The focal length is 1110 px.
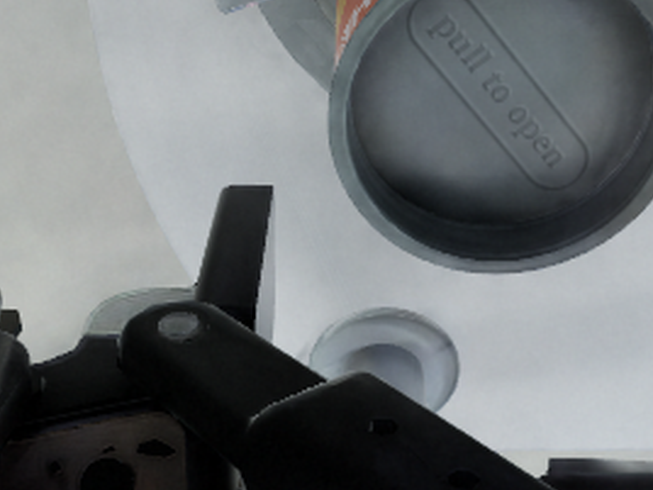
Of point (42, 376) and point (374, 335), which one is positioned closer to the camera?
point (42, 376)

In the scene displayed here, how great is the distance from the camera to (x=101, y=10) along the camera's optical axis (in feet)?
0.911

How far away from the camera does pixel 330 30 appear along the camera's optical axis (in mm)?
267

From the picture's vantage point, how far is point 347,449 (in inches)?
3.37

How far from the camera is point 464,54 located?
0.209m

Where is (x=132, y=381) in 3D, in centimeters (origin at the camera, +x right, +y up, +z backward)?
(-1.9, -1.4, -10.9)

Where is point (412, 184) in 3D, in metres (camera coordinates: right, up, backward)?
(0.017, 0.012, -0.223)

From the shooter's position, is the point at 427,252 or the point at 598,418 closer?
the point at 427,252

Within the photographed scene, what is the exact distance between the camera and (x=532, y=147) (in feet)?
0.716

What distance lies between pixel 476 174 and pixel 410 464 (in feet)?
0.470

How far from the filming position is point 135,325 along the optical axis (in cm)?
11.1

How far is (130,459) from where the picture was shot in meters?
0.108

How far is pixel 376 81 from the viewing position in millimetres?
212

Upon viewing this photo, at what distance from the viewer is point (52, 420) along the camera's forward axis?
0.344 feet

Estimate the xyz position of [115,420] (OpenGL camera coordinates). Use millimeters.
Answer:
(-20, -17, -105)

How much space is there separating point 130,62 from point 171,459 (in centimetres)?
19.0

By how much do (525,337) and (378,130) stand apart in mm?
129

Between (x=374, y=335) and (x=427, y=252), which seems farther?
(x=374, y=335)

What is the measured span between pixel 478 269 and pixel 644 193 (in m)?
0.035

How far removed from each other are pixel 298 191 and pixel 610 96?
110mm

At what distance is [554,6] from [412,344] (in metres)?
0.142

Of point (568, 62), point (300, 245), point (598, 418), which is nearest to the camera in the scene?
point (568, 62)

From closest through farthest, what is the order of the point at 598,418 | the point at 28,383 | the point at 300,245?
the point at 28,383
the point at 300,245
the point at 598,418
